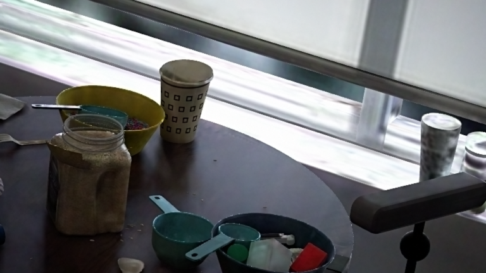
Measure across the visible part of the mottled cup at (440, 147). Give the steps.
Real size ~ 6.5 cm
Endpoints: (420, 146), (456, 148)
Apparent size = sqrt((456 - 420)**2 + (148 - 146)**2) = 36 px
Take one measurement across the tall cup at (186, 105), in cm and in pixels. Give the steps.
Real size ~ 13.9 cm
Endpoints: (186, 59), (186, 142)
Apparent size = 142 - 59 = 83 px
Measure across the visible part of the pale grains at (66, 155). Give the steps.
Real size ~ 7.3 cm
Endpoints: (46, 144), (91, 169)
Apparent size = sqrt((91 - 46)**2 + (169 - 144)**2) = 51 px
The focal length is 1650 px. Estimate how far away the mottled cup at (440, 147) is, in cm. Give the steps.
Distance from the camera = focal length * real size / apparent size = 1650 * 6.5 / 36 = 297.9 cm
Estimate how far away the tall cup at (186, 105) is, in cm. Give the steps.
Distance from the camera = focal length * real size / apparent size = 1650 * 13.9 / 83 = 276.3 cm
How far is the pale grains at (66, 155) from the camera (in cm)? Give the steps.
Distance from the camera = focal length * real size / apparent size = 1650 * 7.3 / 51 = 236.2 cm
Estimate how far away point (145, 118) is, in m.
2.689
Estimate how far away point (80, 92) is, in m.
2.689
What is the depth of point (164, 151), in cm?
266.9
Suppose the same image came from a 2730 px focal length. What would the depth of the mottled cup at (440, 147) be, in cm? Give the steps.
Distance from the camera = focal length * real size / apparent size = 2730 * 6.5 / 36 = 492.9 cm
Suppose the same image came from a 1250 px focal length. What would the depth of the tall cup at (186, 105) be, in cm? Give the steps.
Distance from the camera = focal length * real size / apparent size = 1250 * 13.9 / 83 = 209.3 cm
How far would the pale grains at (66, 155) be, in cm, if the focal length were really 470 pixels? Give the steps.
Distance from the camera = focal length * real size / apparent size = 470 * 7.3 / 51 = 67.3 cm
